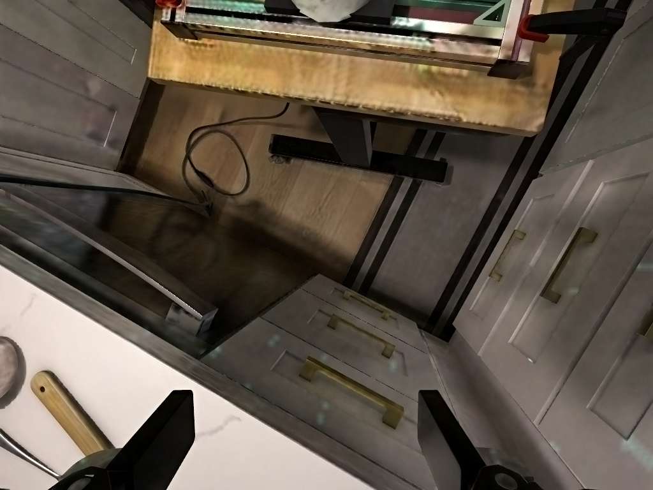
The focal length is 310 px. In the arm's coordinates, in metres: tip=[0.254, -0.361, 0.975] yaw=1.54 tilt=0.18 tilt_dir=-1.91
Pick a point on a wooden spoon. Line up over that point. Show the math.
Wooden spoon: pixel (71, 421)
Where the gripper would land: (371, 247)
Error right in the picture ≈ -0.284 m
Error up in the picture ≈ -0.128 m
Picture right, in the arm's axes = (cos(yaw), sin(yaw)) = (cos(1.54), sin(1.54)) = (0.031, 1.000)
Picture up, in the arm's axes = (-sin(yaw), cos(yaw)) = (-1.000, 0.031)
Move = error right × picture right + error up × picture up = -0.284 × (0.031, 1.000) + (-0.128) × (-1.000, 0.031) = (0.119, -0.288) m
Target = tip + move = (0.254, -0.361) + (0.119, -0.288) = (0.373, -0.649) m
Distance to move = √(0.119² + (-0.288)²) = 0.312 m
Already lined up (within 0.02 m)? 0.312 ≥ 0.02, so no
